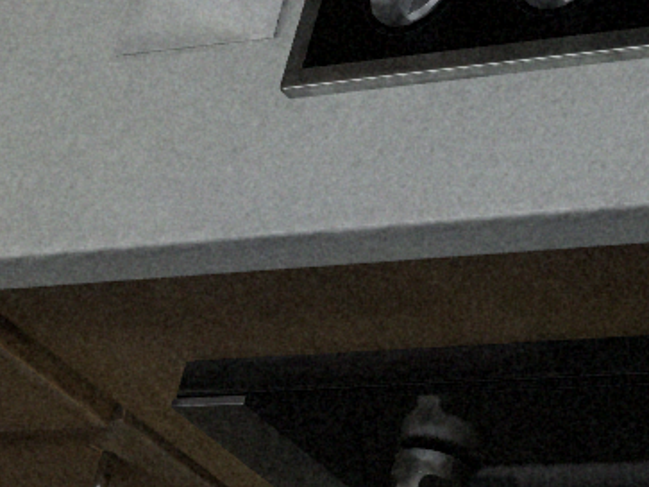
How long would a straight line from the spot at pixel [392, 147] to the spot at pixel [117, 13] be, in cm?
20
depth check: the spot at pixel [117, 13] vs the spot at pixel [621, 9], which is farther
spot at pixel [117, 13]
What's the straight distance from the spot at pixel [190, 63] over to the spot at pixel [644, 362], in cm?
24
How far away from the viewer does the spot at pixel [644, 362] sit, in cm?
129
